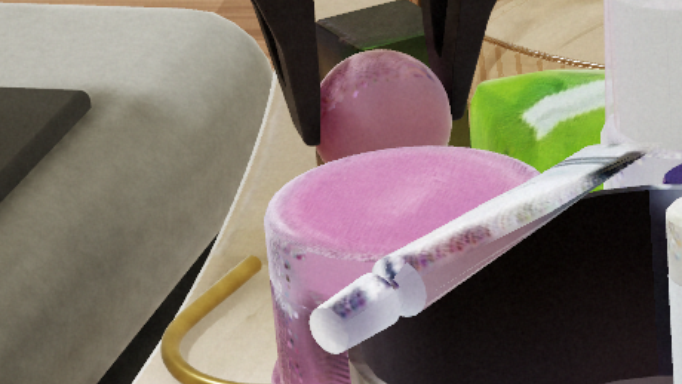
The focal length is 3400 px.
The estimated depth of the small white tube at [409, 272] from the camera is 0.65 metres.
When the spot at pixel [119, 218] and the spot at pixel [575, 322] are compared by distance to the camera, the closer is the spot at pixel [575, 322].
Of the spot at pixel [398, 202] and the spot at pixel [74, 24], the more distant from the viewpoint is the spot at pixel [74, 24].
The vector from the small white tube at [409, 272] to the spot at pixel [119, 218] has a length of 0.65 metres.
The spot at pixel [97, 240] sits 1.27 metres from the camera.
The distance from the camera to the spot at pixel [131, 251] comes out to 1.30 metres.
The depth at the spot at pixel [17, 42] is 1.42 metres.
